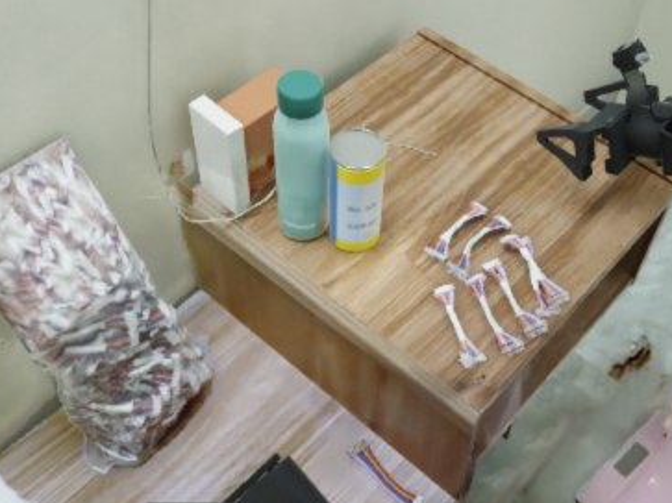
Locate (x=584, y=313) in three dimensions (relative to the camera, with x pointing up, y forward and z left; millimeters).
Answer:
(-84, 1184, -337)

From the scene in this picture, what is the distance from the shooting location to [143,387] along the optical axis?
1.008 meters

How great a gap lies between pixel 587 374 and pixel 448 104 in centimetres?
92.2

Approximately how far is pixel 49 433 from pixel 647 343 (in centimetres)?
131.3

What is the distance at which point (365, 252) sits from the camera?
100.2 centimetres

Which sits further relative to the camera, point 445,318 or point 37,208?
point 445,318

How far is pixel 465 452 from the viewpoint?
0.925m

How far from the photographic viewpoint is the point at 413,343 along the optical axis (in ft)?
3.044

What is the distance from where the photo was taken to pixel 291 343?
1.089 m

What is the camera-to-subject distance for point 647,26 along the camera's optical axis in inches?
82.86

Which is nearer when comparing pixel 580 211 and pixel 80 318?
pixel 80 318

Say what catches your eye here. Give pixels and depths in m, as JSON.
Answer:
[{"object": "white box", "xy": [223, 176], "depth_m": 0.998}, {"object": "teal bottle", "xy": [298, 165], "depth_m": 0.915}]

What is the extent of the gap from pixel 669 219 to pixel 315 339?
1400 mm

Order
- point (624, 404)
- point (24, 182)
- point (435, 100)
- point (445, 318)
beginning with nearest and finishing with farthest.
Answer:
point (24, 182)
point (445, 318)
point (435, 100)
point (624, 404)

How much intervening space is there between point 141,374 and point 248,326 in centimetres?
20.7

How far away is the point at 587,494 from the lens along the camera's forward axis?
1.670m

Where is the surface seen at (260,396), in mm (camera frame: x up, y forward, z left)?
(-178, 1105, 91)

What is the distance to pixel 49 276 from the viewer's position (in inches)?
35.11
